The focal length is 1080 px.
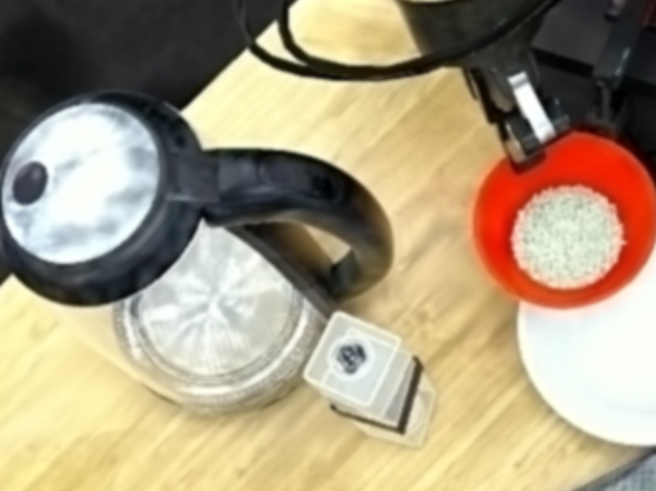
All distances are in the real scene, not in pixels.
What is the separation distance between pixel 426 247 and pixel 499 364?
10.3cm

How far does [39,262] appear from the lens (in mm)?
573

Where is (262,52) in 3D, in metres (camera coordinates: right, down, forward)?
(-0.031, -0.093, 0.535)

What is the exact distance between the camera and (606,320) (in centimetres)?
72.6

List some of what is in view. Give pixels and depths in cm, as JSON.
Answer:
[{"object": "glass kettle", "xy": [181, 276], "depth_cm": 58.4}, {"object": "rice", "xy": [570, 222], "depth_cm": 66.3}, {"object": "clear grinder", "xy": [381, 368], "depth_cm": 59.8}]

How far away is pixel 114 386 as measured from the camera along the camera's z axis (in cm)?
80.5

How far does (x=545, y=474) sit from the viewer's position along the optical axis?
2.308 feet

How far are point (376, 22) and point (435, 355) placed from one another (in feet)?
0.902

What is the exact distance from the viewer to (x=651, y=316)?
719 millimetres

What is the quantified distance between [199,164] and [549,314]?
269mm

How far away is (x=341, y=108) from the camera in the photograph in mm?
839

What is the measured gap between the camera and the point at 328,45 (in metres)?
0.862

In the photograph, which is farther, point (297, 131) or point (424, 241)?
point (297, 131)

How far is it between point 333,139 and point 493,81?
283 millimetres

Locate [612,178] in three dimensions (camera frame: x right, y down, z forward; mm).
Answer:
(176, -41, 663)

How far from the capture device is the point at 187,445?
2.538 feet
